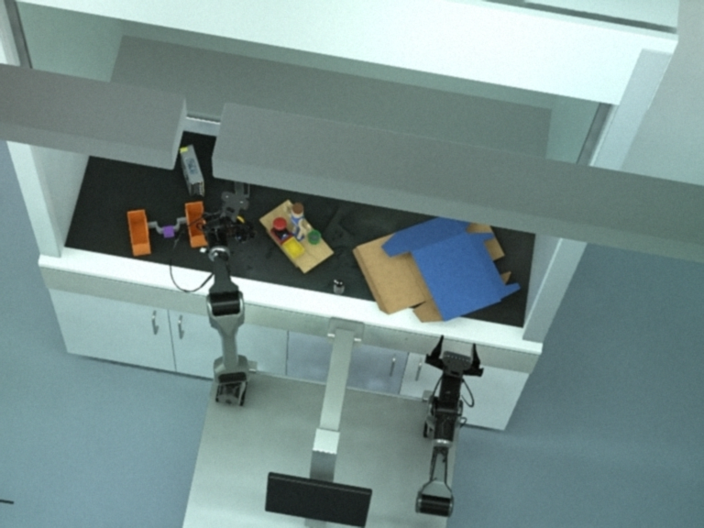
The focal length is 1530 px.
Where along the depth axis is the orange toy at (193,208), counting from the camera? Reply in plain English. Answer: Seen from the camera, the orange toy at (193,208) lies at a depth of 4.47 m.
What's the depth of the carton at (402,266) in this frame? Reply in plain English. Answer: The depth at the carton at (402,266) is 4.46 m.
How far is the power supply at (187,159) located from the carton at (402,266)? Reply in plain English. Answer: Straight-line distance, the power supply at (187,159) to the carton at (402,266): 0.70 m.
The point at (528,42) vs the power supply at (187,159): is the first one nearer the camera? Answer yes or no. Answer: Yes
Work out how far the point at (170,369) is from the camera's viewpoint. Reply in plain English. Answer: From where the picture was taken, the point at (170,369) is about 5.04 m away.
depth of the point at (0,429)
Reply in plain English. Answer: The camera is separated from the point at (0,429) by 5.02 m.
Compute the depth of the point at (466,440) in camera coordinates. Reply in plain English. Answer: The point at (466,440) lies at roughly 5.09 m from the camera.
